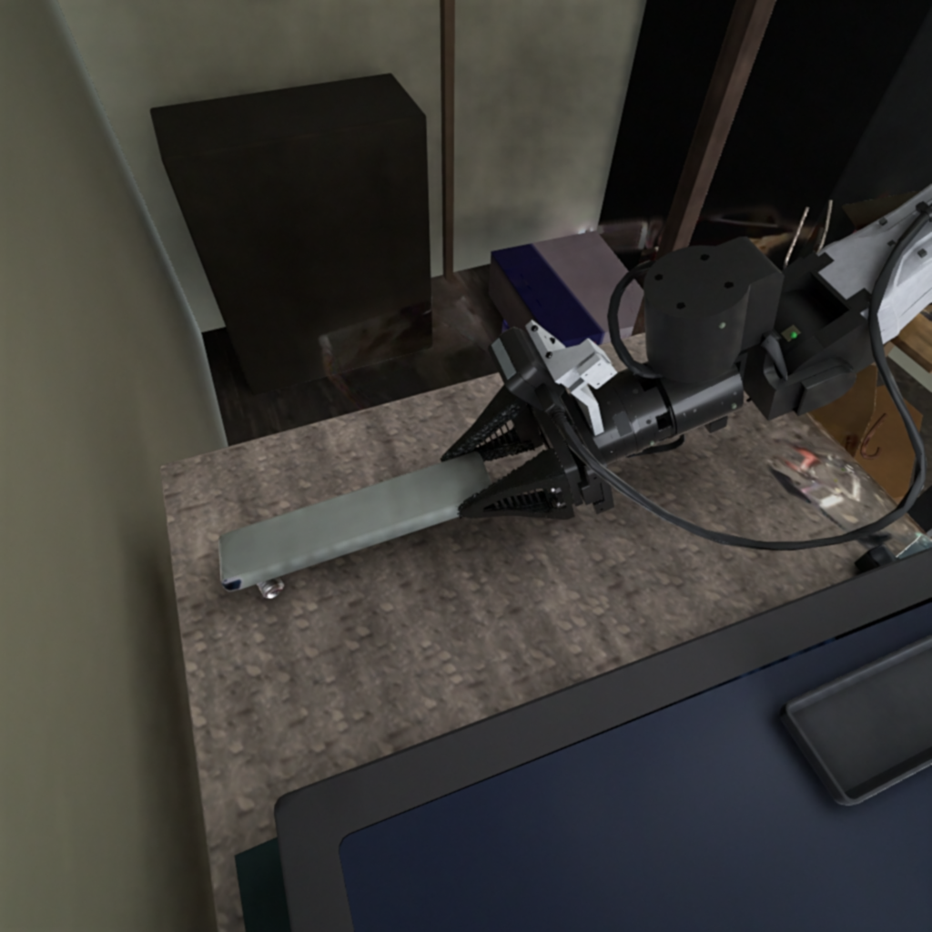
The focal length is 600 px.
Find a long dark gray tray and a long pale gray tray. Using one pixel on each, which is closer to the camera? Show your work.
Long dark gray tray: at (875, 720), depth ≈ 30.3 cm
Long pale gray tray: at (372, 525), depth ≈ 41.6 cm
Depths: 30.3 < 41.6
Answer: long dark gray tray
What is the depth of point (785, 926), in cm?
25.4
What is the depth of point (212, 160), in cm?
126.2
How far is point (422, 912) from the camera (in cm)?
25.5
